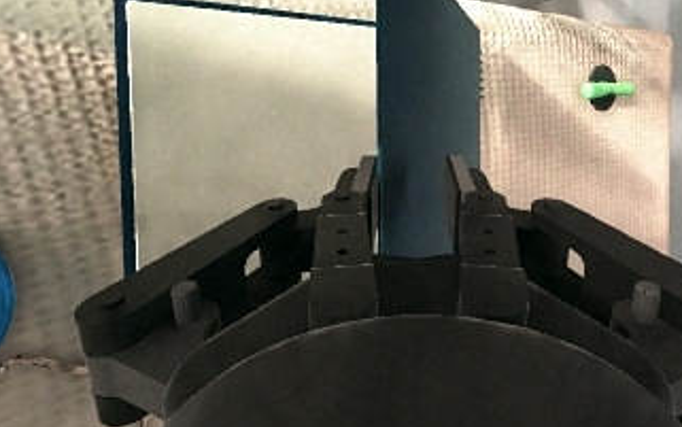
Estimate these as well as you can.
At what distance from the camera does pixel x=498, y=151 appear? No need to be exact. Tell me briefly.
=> In camera coordinates, pixel x=498, y=151 has a depth of 0.46 meters.
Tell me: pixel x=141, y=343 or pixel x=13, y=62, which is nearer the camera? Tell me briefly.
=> Of the two, pixel x=141, y=343 and pixel x=13, y=62, the one nearest the camera is pixel x=141, y=343.
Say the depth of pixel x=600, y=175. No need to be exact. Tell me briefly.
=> The z-distance from the camera to pixel x=600, y=175 is 0.55 meters.
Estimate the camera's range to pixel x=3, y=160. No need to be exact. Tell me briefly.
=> The camera is separated from pixel x=3, y=160 by 0.28 meters.
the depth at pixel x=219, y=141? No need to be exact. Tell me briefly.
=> From where the picture was taken, pixel x=219, y=141 is about 0.32 meters away.
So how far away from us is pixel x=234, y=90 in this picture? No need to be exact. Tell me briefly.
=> Pixel x=234, y=90 appears at a camera distance of 0.32 meters.
